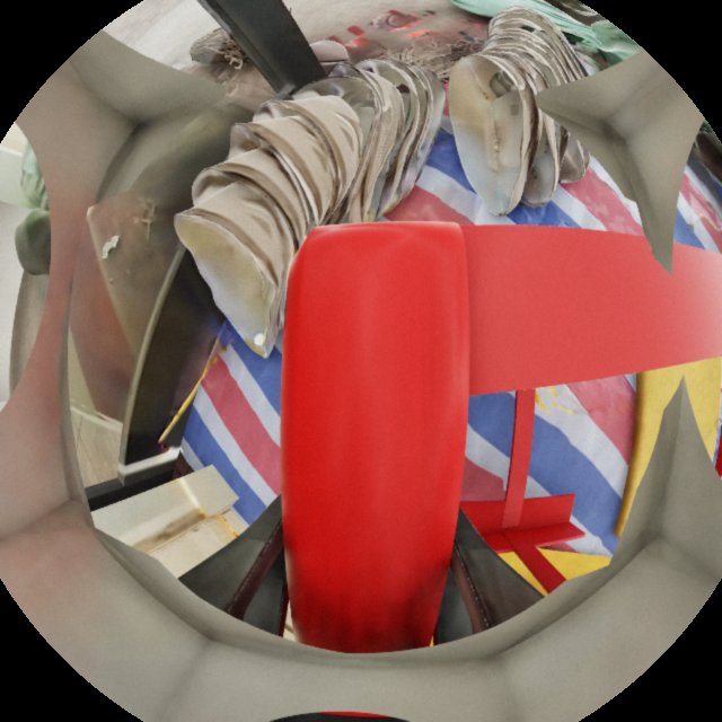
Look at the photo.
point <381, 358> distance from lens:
6.4 centimeters
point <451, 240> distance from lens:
6.5 centimeters
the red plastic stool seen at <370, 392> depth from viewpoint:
6.4 centimeters
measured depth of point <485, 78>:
25.8 centimeters
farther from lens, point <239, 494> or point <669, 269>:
point <239, 494>
